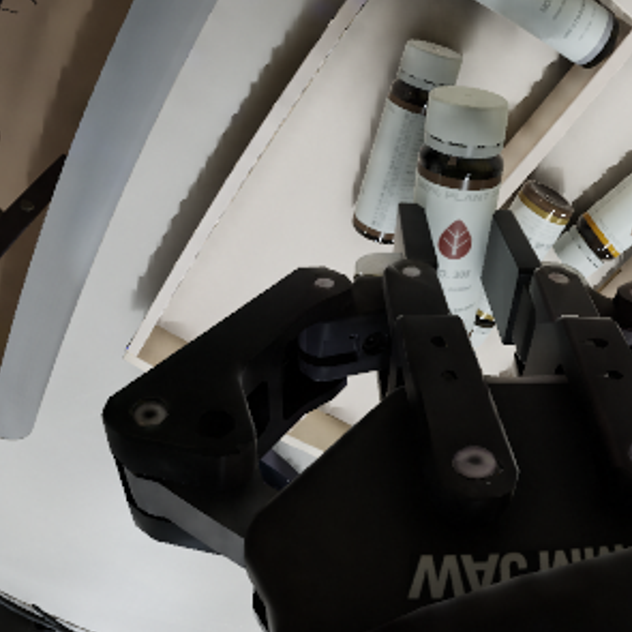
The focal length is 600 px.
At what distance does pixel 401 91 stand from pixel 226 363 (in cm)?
14.2

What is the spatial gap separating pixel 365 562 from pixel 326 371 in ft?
0.19

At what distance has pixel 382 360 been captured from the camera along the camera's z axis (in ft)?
0.42

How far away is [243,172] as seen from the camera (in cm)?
21.9

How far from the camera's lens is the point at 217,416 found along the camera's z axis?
0.09m

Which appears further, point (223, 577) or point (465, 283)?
point (223, 577)

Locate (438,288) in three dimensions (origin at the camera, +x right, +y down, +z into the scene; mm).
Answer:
(24, -5, 118)

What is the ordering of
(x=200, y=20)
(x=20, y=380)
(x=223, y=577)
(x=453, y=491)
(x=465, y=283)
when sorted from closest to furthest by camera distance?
(x=453, y=491) < (x=465, y=283) < (x=200, y=20) < (x=20, y=380) < (x=223, y=577)

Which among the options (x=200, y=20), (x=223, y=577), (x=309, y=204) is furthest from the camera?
(x=223, y=577)

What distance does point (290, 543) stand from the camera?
7.2 cm

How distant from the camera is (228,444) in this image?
0.08 meters

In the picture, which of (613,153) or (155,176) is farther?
(155,176)

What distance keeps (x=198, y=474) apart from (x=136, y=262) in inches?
8.69

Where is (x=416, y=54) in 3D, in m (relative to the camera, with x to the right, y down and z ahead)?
(0.034, -0.090, 0.191)

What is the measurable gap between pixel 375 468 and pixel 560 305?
5.5 cm

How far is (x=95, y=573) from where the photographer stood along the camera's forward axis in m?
0.51

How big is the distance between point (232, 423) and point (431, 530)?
33 millimetres

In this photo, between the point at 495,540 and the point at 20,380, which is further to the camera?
the point at 20,380

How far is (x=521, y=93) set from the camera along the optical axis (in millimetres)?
214

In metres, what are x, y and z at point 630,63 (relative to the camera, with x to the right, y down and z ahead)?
(0.126, -0.098, 0.200)

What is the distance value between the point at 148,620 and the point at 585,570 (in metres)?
0.64

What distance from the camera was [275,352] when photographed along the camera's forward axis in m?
0.11

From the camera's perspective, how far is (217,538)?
85mm
